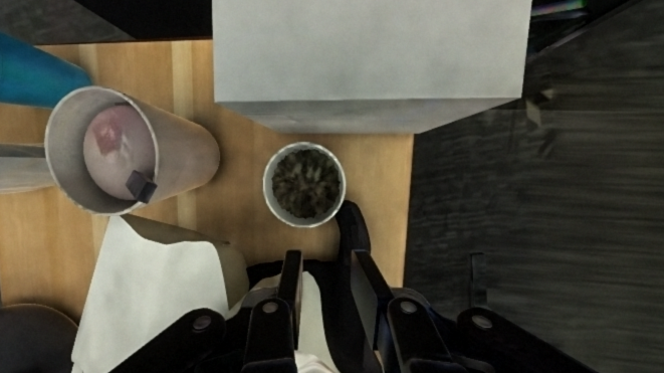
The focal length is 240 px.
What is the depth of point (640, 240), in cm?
112.6
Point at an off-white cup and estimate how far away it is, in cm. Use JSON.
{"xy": [191, 162], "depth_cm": 22.6}
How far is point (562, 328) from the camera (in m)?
1.208
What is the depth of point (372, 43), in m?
0.120
